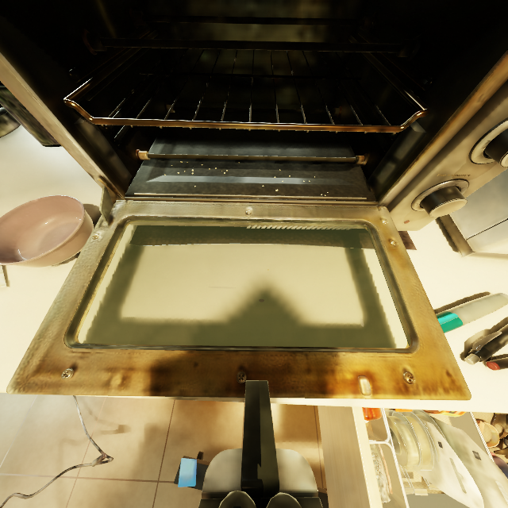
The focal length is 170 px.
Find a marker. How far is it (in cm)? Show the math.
Location: (478, 305)
Edges: (470, 300), (477, 319)
Apparent size = sqrt((477 - 470)^2 + (319 - 300)^2) = 20 px
Actual size: about 2.4 cm
Distance from the camera = focal length * actual size / apparent size = 170 * 2.4 / 20 = 20.4 cm
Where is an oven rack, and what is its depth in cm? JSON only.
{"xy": [420, 105], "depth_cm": 14.9}
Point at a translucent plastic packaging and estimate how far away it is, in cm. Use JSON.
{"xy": [460, 479], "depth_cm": 22.8}
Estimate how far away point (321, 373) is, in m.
0.13
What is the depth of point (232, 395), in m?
0.12
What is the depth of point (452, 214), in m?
0.26
